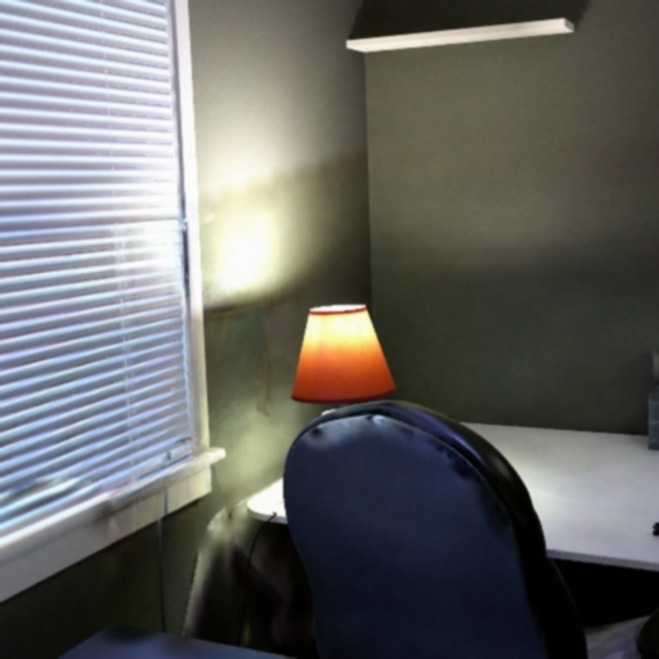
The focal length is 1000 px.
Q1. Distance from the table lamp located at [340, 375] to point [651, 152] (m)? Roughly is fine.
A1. 0.9 m

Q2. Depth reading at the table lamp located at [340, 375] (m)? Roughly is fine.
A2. 1.9 m

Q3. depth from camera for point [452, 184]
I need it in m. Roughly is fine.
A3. 2.5 m

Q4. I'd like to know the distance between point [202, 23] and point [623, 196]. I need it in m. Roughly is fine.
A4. 1.0 m

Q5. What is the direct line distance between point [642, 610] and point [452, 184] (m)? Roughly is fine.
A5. 1.1 m

